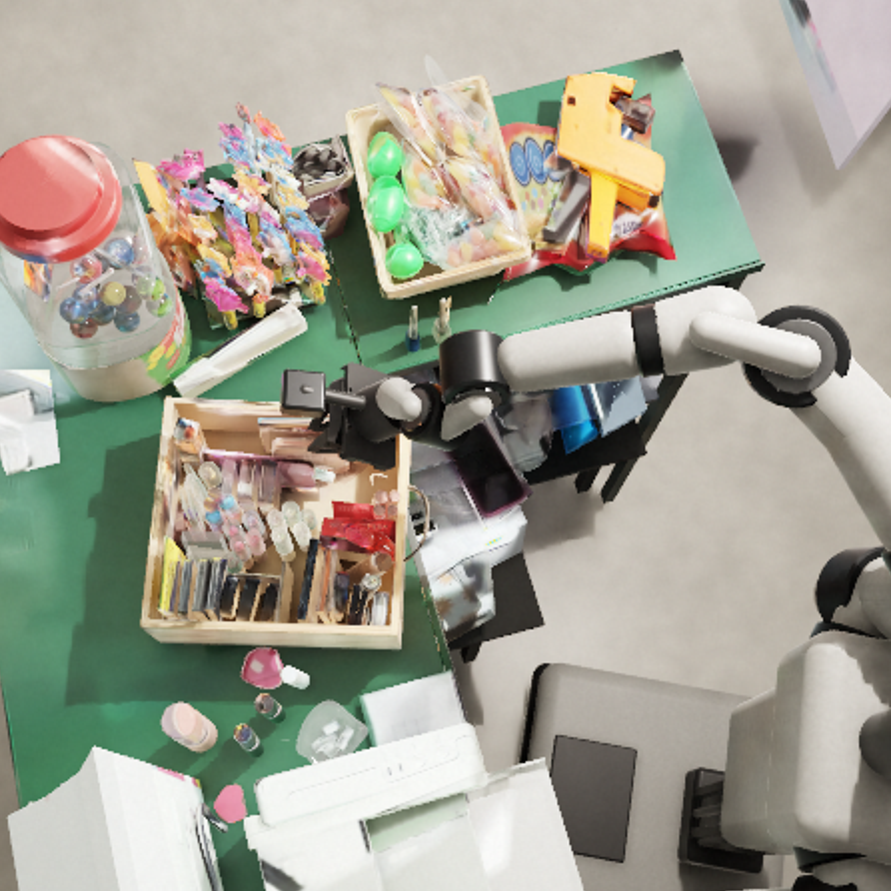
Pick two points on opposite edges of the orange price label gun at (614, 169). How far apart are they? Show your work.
Actual span: about 13.8 cm
Edges: (549, 157), (663, 179)
Apparent span = sqrt((663 - 549)^2 + (179 - 157)^2) = 116 px
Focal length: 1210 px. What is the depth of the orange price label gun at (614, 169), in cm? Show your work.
Distance = focal length * actual span / apparent span = 1210 * 13.8 / 116 = 143.9 cm
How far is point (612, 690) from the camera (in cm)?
221.1
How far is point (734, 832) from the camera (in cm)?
136.8
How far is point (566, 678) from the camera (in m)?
2.22
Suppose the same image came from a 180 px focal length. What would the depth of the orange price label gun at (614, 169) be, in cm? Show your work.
Distance = focal length * actual span / apparent span = 180 * 13.8 / 116 = 21.4 cm
